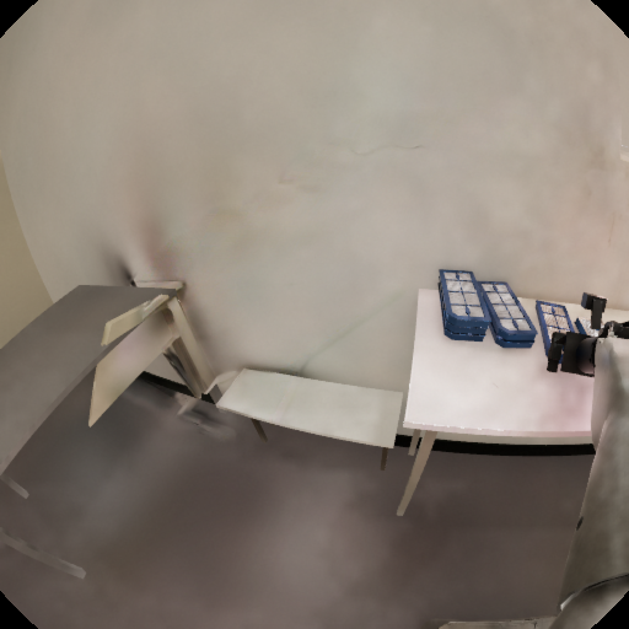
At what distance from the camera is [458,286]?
577 millimetres

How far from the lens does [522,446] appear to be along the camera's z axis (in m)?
0.90

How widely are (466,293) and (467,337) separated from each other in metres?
0.10

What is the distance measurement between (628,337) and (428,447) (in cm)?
47.0

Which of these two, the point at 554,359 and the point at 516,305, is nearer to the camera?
the point at 554,359

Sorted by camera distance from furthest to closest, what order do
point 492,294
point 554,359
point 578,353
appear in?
point 492,294
point 554,359
point 578,353

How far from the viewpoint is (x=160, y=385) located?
5.324ft

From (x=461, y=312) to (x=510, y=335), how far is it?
0.11 m

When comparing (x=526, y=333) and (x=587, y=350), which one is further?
(x=526, y=333)

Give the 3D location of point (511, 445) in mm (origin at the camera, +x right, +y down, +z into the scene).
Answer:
(821, 544, 918)

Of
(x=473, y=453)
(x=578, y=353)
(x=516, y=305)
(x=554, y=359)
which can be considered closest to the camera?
(x=578, y=353)

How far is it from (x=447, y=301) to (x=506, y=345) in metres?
0.15

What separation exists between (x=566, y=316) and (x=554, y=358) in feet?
0.78

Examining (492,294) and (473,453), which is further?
(473,453)

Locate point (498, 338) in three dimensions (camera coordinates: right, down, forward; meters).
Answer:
(0.355, 0.046, 0.478)

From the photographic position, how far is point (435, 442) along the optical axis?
1.04 m

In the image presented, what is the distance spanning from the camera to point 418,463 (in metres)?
0.61

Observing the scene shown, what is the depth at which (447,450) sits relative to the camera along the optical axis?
1048 millimetres

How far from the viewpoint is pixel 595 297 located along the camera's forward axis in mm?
308

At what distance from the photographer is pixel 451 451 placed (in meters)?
1.05

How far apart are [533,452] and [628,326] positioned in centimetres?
107.8

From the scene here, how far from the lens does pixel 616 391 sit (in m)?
0.14

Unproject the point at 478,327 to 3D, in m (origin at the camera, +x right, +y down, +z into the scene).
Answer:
(0.308, 0.024, 0.482)
